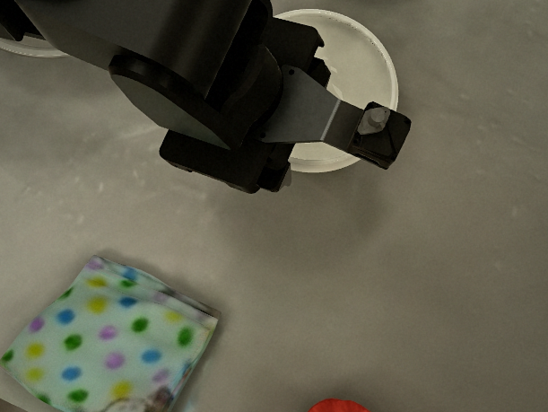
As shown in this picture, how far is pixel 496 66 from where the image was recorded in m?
0.644

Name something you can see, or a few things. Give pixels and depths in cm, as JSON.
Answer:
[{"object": "colourful dotted cloth", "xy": [117, 345], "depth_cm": 54.3}]

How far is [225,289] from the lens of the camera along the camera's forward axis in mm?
587

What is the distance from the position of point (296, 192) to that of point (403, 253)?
0.296ft

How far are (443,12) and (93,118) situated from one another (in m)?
0.288

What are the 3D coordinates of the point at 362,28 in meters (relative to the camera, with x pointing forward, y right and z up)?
(0.592, 0.064, 0.128)

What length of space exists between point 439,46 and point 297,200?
171mm

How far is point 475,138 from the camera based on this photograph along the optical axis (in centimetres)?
62.6

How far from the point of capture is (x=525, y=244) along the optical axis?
60.4 centimetres

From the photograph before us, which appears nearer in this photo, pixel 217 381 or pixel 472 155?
pixel 217 381

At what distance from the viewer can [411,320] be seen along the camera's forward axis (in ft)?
1.920

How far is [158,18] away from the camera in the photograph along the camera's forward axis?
1.226 ft

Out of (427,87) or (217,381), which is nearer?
(217,381)

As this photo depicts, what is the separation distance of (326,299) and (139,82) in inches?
10.27

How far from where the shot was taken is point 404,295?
1.936 ft

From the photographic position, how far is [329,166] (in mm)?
565

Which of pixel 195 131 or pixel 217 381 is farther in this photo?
pixel 217 381

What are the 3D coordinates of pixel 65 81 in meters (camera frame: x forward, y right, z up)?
(0.628, -0.159, 0.095)
